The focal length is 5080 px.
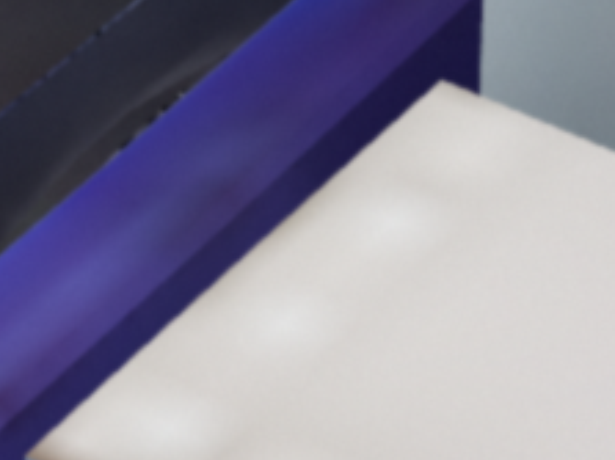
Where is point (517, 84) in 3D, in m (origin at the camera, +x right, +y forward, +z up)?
(0.023, 0.558, 0.016)

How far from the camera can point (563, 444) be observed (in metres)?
0.47

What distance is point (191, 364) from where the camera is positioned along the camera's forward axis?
0.48m

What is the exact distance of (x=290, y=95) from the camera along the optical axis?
2.014 feet

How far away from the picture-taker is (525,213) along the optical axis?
49.8cm

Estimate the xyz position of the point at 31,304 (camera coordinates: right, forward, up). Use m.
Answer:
(-0.032, 0.583, -0.009)

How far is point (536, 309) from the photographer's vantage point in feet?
1.60

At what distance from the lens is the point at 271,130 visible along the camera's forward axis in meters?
0.61

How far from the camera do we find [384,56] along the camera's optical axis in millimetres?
620

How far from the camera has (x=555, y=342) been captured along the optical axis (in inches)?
19.01

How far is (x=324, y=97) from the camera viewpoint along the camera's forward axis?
2.010ft

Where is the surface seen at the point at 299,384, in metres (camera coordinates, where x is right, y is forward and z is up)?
(-0.001, 0.478, -0.015)
